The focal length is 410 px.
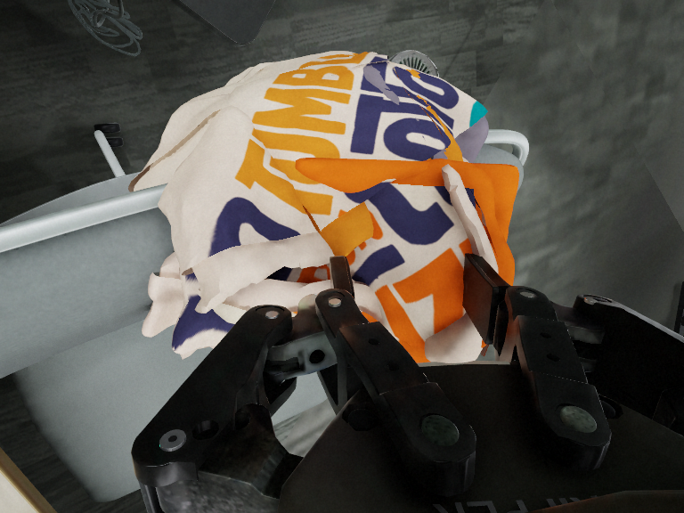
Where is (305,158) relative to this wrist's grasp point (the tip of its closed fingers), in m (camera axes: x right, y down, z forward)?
(-0.040, -0.050, 0.001)

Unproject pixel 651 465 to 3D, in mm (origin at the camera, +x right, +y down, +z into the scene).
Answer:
(55, 37, 73)

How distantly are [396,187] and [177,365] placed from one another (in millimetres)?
666

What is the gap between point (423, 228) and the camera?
6.65 inches

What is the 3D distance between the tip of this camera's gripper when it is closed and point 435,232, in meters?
0.023

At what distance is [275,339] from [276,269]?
0.050 metres

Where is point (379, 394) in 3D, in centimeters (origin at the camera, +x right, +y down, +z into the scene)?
(0.7, 2.6, 7.7)

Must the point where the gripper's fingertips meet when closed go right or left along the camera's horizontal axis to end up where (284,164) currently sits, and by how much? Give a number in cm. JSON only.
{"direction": "left", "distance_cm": 5.0}

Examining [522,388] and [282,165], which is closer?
[522,388]

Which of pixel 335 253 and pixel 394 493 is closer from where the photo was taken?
pixel 394 493

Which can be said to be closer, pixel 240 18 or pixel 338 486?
pixel 338 486

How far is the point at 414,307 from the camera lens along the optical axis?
175 millimetres

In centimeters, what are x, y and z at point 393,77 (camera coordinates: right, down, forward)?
(2.5, -8.9, 20.4)

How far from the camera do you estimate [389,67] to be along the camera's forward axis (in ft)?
0.676

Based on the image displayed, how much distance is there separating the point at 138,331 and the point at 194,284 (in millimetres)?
589

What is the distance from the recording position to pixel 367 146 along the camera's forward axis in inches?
7.12

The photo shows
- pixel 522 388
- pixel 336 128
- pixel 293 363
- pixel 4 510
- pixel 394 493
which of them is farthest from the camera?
pixel 4 510

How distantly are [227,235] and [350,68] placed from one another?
4.54 inches

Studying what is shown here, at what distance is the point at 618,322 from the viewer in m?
0.115

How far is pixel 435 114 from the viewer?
7.96 inches

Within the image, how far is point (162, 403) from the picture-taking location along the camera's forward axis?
2.356 ft

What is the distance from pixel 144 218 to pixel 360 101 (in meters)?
0.108

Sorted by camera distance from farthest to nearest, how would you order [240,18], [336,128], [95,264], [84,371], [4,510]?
[84,371] > [4,510] > [240,18] > [336,128] > [95,264]

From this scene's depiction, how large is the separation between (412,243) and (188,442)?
0.114 m

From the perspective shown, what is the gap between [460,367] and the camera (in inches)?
3.91

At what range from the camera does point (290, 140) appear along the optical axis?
7.11 inches

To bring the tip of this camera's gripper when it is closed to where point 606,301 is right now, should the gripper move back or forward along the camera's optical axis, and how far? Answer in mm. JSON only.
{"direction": "back", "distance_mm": 48}
